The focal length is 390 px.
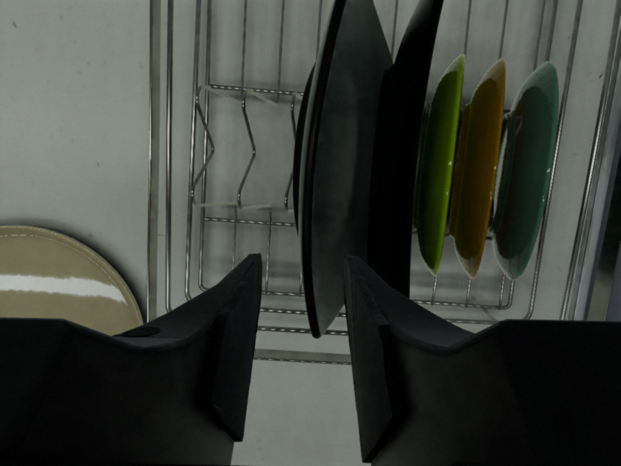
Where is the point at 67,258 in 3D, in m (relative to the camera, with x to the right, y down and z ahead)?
(-0.219, 0.023, 0.349)

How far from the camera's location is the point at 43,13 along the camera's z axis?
1.077ft

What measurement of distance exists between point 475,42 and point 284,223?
0.769 ft

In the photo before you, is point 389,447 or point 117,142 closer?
point 389,447

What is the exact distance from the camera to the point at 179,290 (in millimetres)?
367

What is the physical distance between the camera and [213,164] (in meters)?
0.35

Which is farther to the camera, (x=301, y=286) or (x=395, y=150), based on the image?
(x=301, y=286)

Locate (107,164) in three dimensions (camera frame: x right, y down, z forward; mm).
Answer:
(-182, -61, 348)

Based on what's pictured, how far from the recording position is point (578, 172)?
0.36 m

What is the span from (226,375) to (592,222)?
0.42 meters

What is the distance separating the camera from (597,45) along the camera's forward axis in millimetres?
349

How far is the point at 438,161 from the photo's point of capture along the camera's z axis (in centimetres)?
21.5

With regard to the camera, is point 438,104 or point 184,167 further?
point 184,167

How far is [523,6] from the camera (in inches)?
13.46

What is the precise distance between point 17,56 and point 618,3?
0.47 meters

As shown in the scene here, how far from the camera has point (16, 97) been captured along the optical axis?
33.7 cm

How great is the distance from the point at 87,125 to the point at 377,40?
25.7cm
